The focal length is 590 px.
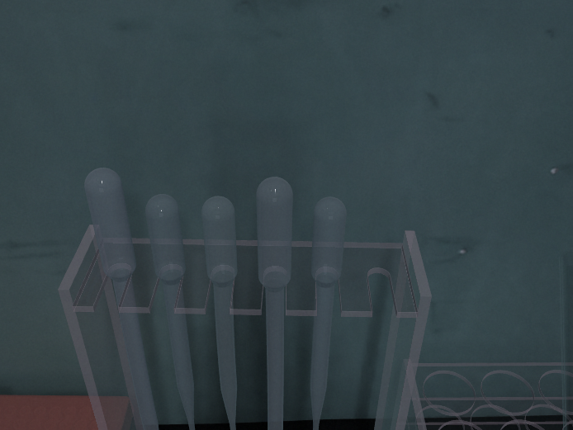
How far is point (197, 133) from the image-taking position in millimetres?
277

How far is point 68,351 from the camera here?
36.6 centimetres

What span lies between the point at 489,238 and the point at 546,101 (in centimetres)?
8.2

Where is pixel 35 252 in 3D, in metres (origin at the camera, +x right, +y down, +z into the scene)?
(-0.134, 0.020, 0.318)

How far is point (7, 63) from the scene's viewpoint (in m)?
0.254

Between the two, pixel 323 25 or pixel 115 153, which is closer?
pixel 323 25

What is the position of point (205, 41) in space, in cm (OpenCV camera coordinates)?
(-3.4, -7.3, 25.0)

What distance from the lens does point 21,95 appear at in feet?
0.862

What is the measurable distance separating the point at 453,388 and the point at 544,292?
0.098 m

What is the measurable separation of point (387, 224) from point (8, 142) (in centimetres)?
19.1

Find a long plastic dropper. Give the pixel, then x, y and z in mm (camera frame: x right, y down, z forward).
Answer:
(122,256), at (-70, 18, 252)

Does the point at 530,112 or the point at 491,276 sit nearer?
the point at 530,112

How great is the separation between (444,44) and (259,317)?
18.7 centimetres

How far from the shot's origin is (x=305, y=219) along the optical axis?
30.9 centimetres

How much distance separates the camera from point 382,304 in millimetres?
349

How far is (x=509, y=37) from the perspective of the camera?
0.252m

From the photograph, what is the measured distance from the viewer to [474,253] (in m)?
0.327

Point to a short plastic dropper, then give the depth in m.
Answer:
(220, 236), 0.240 m

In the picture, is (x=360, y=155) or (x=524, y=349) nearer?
(x=360, y=155)
